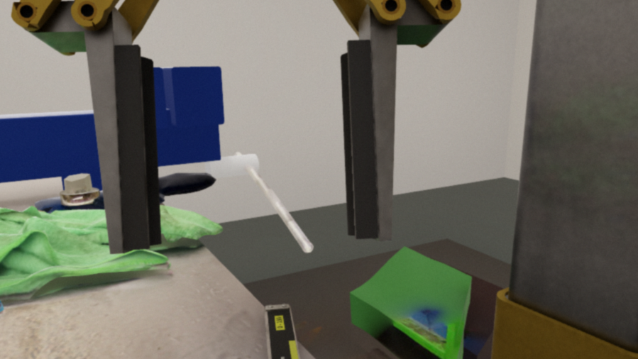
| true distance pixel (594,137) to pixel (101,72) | 41.4 cm. |
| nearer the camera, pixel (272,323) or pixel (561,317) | Pixel (272,323). |
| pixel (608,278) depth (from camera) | 44.1 cm. |
